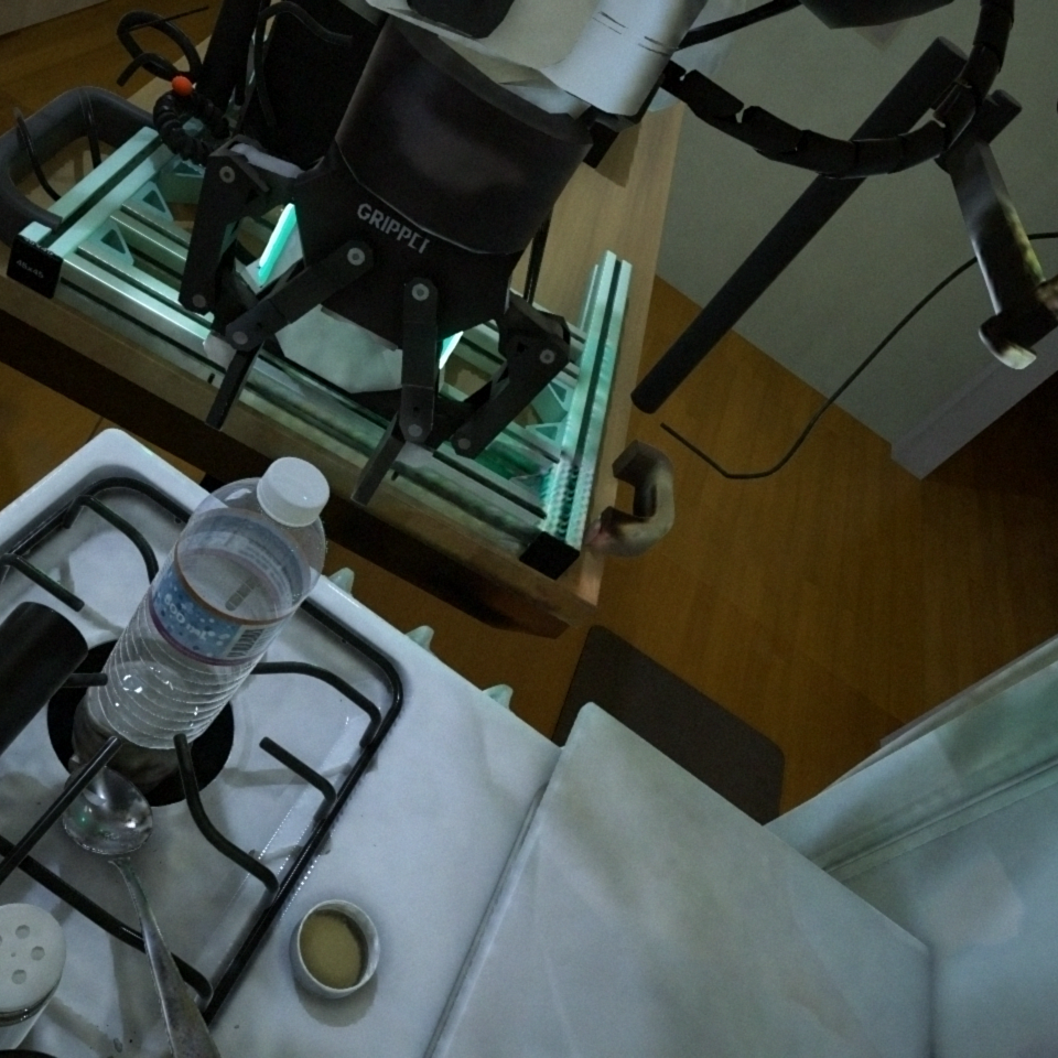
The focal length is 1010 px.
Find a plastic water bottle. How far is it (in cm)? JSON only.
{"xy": [191, 626], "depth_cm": 44.7}
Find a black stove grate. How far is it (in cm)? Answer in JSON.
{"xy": [273, 893], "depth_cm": 48.8}
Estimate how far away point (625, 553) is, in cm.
90.9
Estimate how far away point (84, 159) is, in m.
0.901
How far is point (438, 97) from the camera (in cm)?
29.1
